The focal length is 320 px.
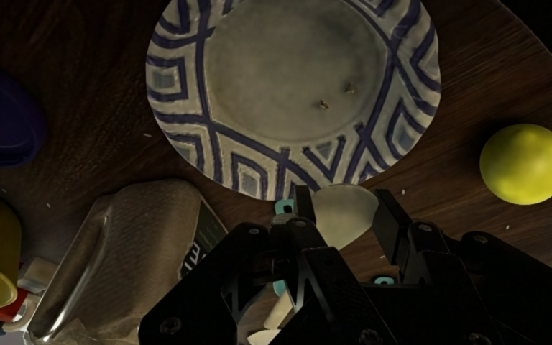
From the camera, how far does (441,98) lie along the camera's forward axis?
0.658ft

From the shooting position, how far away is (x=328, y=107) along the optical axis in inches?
8.19

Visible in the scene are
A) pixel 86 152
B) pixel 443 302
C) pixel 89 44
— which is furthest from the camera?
pixel 86 152

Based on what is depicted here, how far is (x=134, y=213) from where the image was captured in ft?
0.794

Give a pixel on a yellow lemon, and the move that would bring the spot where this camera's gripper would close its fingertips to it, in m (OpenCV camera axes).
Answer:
(520, 177), offset (0.111, -0.013, 0.017)

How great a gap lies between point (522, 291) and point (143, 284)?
189mm

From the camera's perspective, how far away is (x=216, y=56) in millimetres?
185

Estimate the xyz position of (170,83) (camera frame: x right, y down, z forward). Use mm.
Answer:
(-54, -46, 164)

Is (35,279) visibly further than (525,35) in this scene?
Yes

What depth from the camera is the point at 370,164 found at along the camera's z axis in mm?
199

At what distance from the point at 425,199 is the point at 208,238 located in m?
0.185

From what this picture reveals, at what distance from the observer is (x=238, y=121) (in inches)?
8.57

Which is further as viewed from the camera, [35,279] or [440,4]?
[35,279]

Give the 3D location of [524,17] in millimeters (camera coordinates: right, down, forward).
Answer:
(895, -558, 1164)

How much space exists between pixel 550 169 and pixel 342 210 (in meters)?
0.124

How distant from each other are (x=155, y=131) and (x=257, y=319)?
0.378 metres

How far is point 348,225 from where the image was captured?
0.583 ft

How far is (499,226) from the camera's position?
11.66 inches
